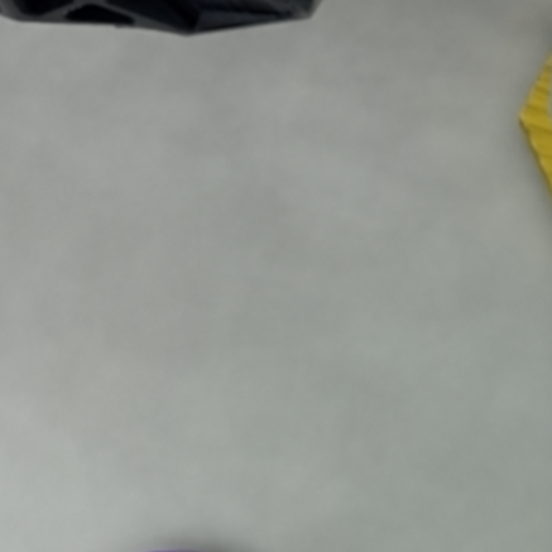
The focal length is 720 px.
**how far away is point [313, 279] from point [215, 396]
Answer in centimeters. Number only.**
3.5

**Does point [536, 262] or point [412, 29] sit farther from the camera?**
point [412, 29]

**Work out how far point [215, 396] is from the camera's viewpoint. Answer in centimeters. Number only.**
16.3

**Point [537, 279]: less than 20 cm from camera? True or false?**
true

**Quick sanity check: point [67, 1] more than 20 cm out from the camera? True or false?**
false

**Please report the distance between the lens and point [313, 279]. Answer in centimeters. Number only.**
16.4

